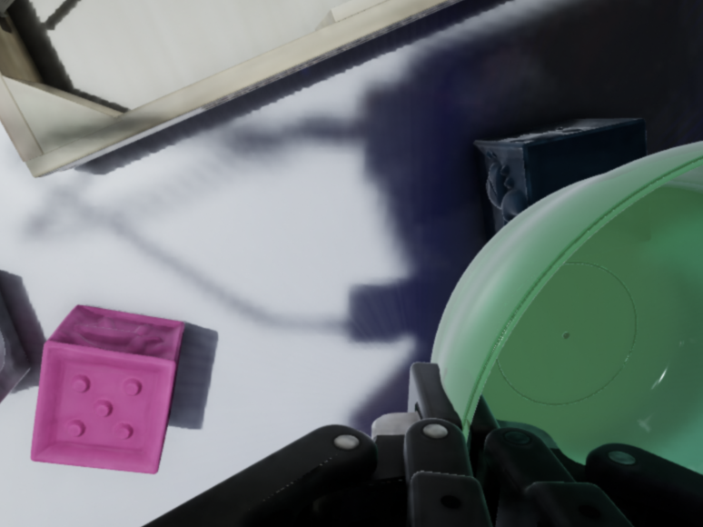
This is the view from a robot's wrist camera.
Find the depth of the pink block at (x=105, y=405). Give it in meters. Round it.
About 0.25 meters.
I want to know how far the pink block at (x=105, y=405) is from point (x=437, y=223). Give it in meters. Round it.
About 0.18 meters.
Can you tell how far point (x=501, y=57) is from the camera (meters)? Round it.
About 0.30 meters.
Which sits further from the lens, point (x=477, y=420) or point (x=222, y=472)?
Point (x=222, y=472).
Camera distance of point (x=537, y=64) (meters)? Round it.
About 0.30 meters.
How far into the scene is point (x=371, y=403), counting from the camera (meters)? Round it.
About 0.33 meters.
